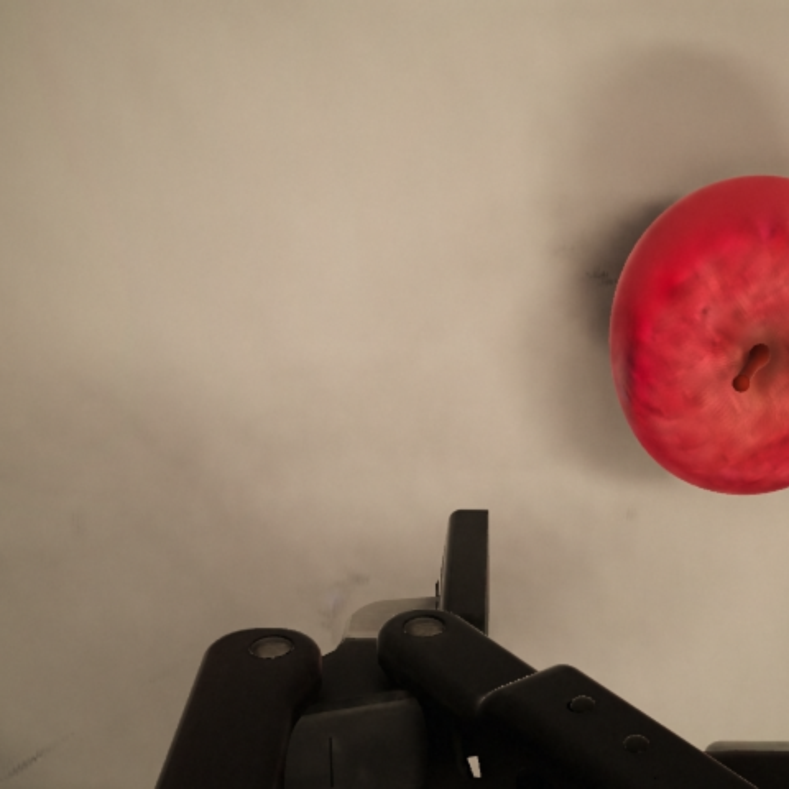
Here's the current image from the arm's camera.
Report the horizontal and vertical correction that brings the gripper in line with the spot at pixel <648, 326>. I need it in centimeters. Roughly is fine. Leave out the unit. Count right and down as positive. [-1, -2]
how should u move the fingers to reach the spot at pixel <137, 5> (side, height, depth)
I need it in centimeters. Roughly is fine. Leave out the unit. Count right and down and forward as positive. [-14, -9, 13]
Which one is less far from the gripper tips: the spot at pixel <559, 115> or the red apple at <697, 327>? red apple at <697, 327>
What's the remaining forward stroke to the spot at pixel <648, 326>? I need it in centimeters. Roughly is fine. Leave out the unit. 8
